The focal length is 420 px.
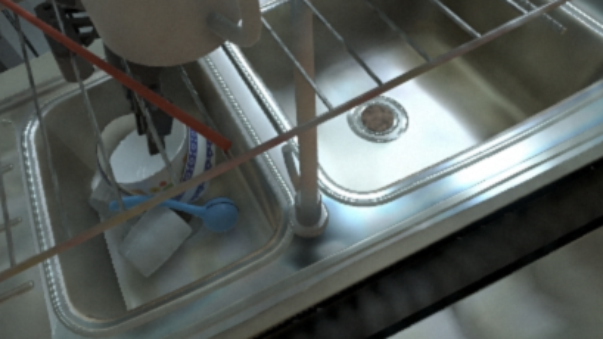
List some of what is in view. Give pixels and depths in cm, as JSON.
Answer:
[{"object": "sink tap", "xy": [307, 223], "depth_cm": 48.7}, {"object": "blue utensil", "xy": [218, 218], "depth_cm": 64.1}, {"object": "red rod", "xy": [105, 67], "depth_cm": 21.8}]

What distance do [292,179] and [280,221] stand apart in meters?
0.060

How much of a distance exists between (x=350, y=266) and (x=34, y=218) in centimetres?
41.8

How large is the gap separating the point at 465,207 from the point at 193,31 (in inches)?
15.83

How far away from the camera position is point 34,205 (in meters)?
0.531

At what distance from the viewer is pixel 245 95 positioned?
616 millimetres

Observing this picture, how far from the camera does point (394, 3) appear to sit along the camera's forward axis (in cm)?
84.1

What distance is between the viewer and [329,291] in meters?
0.468

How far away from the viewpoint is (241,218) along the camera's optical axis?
0.699 m

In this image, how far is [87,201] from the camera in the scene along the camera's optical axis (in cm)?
68.8

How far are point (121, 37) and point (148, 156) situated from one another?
1.726 feet

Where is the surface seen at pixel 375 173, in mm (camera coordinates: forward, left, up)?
(736, -121, -7)

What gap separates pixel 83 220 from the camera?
2.065ft

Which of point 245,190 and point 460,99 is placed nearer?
point 245,190

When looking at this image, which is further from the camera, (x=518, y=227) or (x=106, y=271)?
(x=518, y=227)

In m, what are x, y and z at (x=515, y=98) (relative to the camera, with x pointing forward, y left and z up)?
(0.788, -0.362, 0.122)

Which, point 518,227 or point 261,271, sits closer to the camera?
point 261,271

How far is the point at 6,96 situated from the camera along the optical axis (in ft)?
2.126
